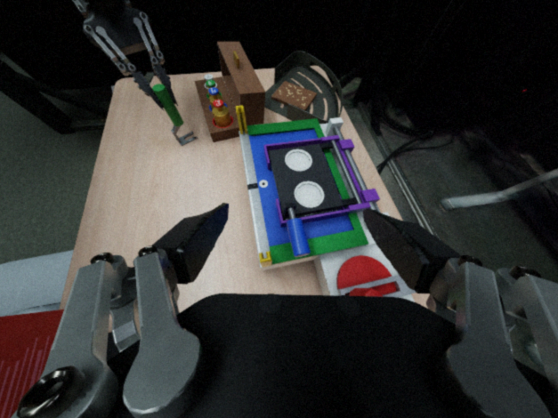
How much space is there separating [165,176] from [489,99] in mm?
1893

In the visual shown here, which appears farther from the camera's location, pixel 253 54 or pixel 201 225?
pixel 253 54

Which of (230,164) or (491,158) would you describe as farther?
(491,158)

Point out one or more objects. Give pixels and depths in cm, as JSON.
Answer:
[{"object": "slotted corner shelf tray", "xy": [299, 65], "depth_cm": 54.0}, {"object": "tester", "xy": [317, 192], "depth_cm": 27.7}]

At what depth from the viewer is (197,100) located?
1.508ft

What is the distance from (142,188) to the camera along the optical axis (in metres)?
0.348

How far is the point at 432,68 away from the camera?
1081 mm

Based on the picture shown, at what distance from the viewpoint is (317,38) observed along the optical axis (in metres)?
1.035

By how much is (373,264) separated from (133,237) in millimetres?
404

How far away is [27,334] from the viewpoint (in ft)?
0.592

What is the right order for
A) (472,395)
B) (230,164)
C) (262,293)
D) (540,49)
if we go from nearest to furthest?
(472,395), (262,293), (230,164), (540,49)

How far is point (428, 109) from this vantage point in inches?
44.80

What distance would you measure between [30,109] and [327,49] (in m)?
1.734

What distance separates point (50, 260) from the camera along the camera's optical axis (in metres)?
0.574

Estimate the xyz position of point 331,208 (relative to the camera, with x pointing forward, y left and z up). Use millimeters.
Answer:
(266, -81, 1)

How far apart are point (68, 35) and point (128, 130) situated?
111.2 cm

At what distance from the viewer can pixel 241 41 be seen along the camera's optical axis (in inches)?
40.43

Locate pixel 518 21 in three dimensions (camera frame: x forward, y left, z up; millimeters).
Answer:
(746, -1039, 814)
